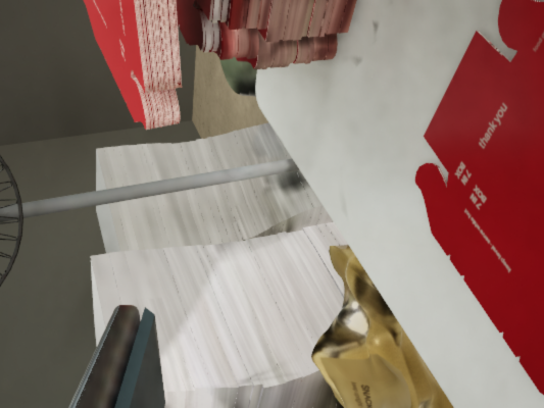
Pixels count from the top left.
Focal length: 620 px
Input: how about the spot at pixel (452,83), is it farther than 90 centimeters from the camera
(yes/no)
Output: no
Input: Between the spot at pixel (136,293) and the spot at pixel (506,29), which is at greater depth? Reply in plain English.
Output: The spot at pixel (136,293) sits farther back.
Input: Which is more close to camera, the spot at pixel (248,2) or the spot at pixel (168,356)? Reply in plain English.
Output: The spot at pixel (248,2), by the look of it.
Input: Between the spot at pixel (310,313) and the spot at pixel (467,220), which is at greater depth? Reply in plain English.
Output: The spot at pixel (310,313) is further.
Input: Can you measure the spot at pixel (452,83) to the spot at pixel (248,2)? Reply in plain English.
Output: About 20.5 centimeters apart.
